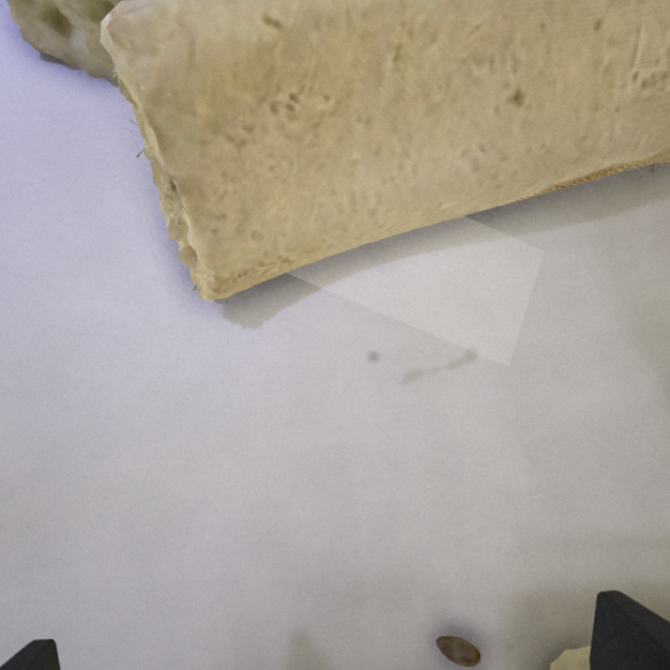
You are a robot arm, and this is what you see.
The spot at (137,202) sits 22.1cm from the camera.
The dark brown seed near (464,648) sits 20.8cm from the camera.
The loofah sponge near (290,134) sits 17.9cm from the camera.
The spot at (433,548) sits 21.6cm from the camera.
The spot at (332,422) sits 21.8cm from the camera.
The spot at (598,489) sits 21.9cm from the camera.
The spot at (635,577) appears at a camera distance of 21.7cm.
